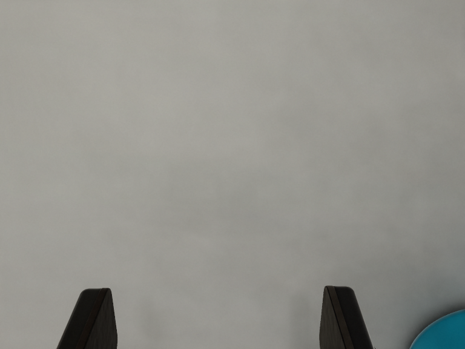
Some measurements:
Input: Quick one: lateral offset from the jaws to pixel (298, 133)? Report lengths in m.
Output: right: 0.028 m
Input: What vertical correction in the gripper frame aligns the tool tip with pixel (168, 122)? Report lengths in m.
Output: up: 0.037 m
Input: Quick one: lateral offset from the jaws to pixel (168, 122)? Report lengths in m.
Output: left: 0.019 m
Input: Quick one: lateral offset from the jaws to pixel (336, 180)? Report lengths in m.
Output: right: 0.044 m
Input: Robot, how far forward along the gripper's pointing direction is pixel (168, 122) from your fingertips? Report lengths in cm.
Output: 5.5 cm
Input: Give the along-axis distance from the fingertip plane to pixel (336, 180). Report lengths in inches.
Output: 2.1 in
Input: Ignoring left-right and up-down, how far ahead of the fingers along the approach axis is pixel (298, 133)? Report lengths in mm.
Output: 54 mm
